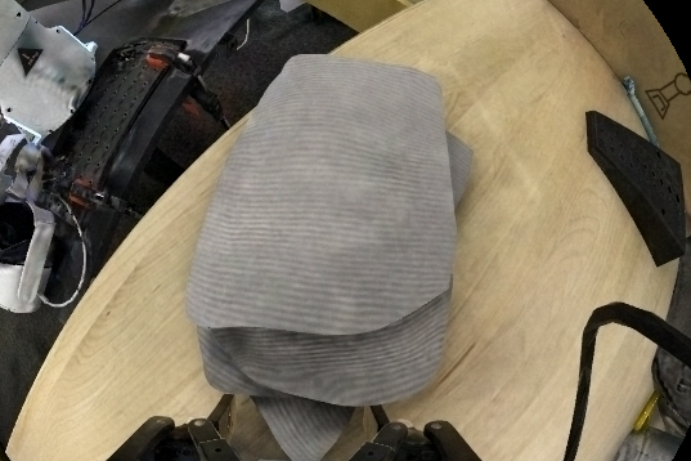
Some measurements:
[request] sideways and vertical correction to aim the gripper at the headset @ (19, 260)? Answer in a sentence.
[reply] The offset is 0.356 m to the left and 0.090 m up.
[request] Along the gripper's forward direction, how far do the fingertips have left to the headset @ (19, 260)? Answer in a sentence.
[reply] That'd be 0.058 m.
